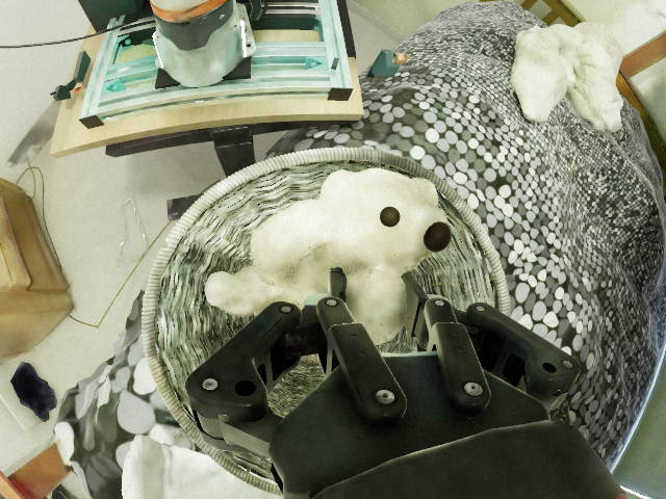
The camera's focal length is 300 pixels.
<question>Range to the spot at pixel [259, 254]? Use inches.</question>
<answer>6.3 in</answer>
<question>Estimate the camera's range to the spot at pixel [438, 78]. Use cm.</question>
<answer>61.2 cm</answer>
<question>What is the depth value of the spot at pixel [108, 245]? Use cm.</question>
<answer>109.9 cm</answer>
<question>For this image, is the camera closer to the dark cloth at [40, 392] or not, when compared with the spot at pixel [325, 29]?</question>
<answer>Nope</answer>
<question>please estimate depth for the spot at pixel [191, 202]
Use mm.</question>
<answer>974 mm</answer>
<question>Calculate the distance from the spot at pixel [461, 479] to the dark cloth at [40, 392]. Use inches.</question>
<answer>72.5 in</answer>
